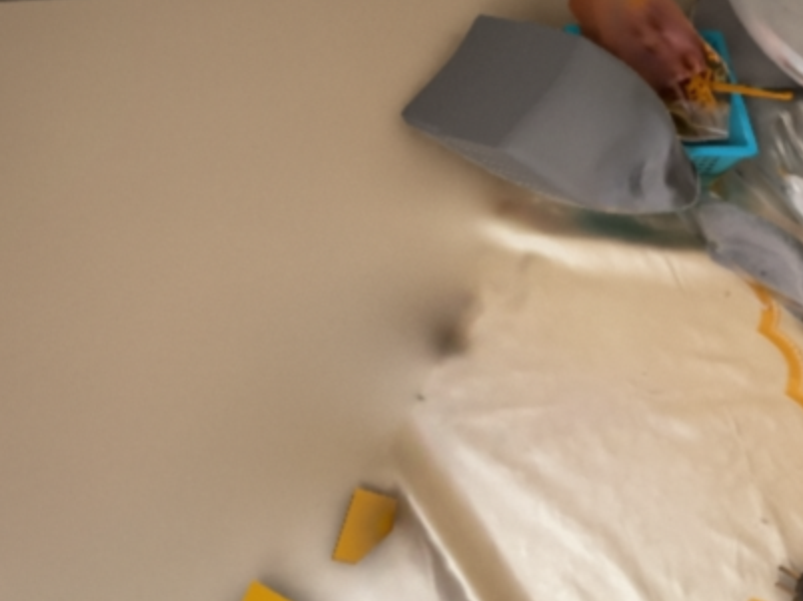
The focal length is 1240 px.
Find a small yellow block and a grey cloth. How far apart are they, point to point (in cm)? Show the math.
Small yellow block: pixel (366, 532), depth ≈ 95.5 cm
Grey cloth: pixel (548, 98), depth ≈ 107.7 cm
Offset in the image plane ≈ 37.9 cm
Depth offset = 107.7 - 95.5 = 12.2 cm
Total distance = √(offset in the image plane² + depth offset²) = √(37.9² + 12.2²) = 39.8 cm
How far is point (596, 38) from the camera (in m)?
1.148
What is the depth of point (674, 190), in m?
1.097
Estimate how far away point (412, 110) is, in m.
1.153
